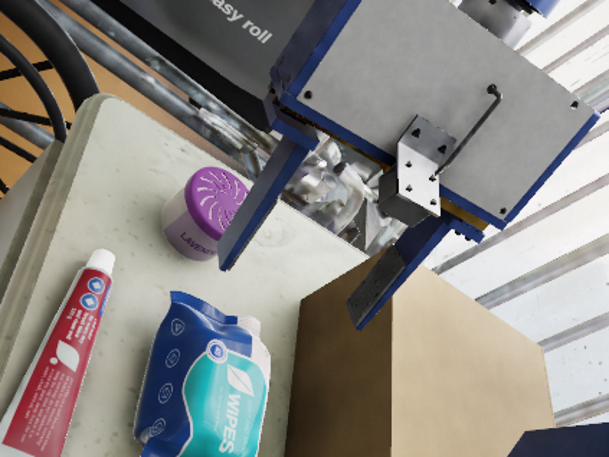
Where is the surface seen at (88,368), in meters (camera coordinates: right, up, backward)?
(-0.132, -0.086, -0.443)

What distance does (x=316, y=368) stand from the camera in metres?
0.538

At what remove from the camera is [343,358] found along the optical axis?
518mm

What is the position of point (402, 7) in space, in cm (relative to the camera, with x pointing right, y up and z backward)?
(4.5, 10.2, -32.8)

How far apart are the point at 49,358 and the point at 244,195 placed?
0.632ft

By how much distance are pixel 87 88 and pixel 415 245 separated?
47.9 cm

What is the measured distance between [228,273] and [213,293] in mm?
26

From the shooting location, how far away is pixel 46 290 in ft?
1.473

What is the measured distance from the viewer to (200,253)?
531mm

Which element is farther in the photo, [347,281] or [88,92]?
[88,92]

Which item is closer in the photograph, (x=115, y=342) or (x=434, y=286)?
(x=115, y=342)

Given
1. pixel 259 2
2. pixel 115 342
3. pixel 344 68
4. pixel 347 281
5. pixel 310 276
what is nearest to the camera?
pixel 344 68

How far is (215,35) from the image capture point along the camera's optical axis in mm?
763

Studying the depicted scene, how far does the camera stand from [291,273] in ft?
2.019

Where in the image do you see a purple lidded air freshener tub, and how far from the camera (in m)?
(179, 215), 0.520 m

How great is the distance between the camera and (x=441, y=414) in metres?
0.484

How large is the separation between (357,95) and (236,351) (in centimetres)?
19.3

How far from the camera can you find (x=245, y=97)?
2.757ft
